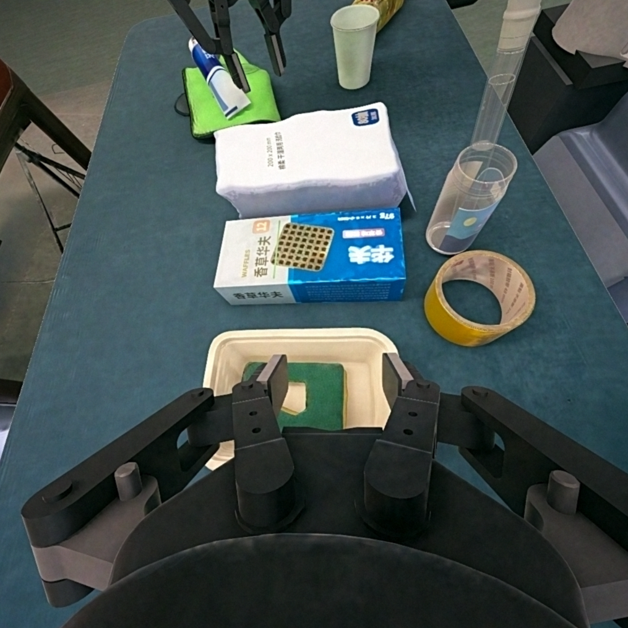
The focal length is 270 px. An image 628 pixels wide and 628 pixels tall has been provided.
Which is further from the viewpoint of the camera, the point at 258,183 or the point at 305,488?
the point at 258,183

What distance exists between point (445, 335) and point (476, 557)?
0.280 metres

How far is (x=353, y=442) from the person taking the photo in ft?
0.253

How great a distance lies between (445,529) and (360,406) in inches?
9.80

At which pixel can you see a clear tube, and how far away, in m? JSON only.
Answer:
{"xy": [499, 81], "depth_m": 0.207}

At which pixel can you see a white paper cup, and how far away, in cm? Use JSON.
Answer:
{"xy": [352, 49], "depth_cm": 43.2}

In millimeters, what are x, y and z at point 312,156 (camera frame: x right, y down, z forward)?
(-2, -175, 305)

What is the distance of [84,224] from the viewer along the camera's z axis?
450mm

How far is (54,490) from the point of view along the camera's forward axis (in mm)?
62

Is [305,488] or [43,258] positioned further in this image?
[43,258]

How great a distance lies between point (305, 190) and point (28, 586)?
494 millimetres

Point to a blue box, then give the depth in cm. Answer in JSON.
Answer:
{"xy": [310, 253], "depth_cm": 30.9}

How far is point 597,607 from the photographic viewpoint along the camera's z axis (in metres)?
0.049

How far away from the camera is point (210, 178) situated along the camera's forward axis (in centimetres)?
45.2

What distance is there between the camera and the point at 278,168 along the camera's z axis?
1.000 ft

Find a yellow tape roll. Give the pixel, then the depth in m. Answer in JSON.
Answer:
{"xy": [502, 284], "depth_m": 0.300}

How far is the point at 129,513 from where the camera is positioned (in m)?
0.065

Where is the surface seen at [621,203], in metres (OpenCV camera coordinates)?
(0.440, -0.159, 0.394)

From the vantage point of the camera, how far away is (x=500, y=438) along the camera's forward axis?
0.267 meters

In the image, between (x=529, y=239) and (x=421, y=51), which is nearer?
(x=529, y=239)

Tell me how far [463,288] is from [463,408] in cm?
26.9

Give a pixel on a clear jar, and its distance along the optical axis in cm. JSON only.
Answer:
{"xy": [450, 231], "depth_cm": 30.2}
